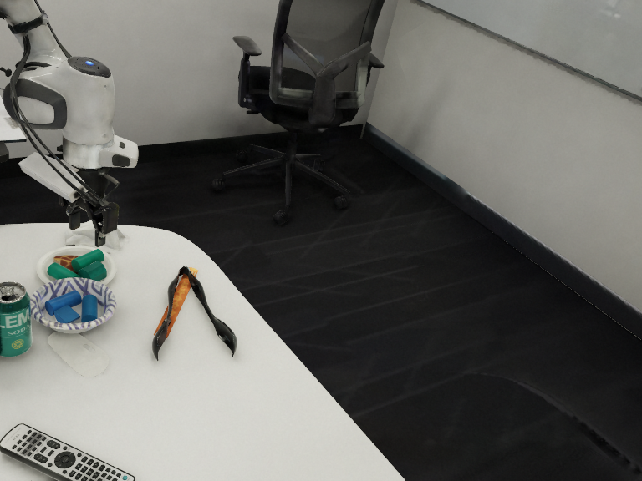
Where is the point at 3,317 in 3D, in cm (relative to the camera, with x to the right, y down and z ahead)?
(-50.6, 12.3, 100.8)

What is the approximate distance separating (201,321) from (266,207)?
192.5 centimetres

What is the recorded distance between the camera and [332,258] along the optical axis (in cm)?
288.2

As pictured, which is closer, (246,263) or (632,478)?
(632,478)

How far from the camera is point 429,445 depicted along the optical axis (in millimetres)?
2093

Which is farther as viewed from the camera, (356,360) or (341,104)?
(341,104)

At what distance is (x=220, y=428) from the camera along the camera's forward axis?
103.6 centimetres

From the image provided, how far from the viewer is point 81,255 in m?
1.324

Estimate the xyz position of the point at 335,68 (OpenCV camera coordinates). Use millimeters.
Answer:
(62, -742, 2782)

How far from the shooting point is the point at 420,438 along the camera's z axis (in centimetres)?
210.9

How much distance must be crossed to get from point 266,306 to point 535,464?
109.2 centimetres

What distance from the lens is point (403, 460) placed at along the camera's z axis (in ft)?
6.625

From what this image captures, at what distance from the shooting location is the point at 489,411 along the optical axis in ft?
7.486

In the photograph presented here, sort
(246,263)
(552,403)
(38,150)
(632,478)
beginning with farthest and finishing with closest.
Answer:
(246,263)
(552,403)
(632,478)
(38,150)

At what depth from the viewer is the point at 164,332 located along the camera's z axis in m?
1.180

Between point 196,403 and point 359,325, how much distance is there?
1505 mm

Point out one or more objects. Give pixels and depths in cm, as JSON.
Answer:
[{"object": "green soda can", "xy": [18, 336], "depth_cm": 104.2}, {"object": "remote control", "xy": [54, 458], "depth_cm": 90.2}, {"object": "chair", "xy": [332, 56], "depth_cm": 284.9}, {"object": "white rounded slab", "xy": [69, 345], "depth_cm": 111.5}]

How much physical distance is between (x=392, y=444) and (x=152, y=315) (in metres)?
1.122
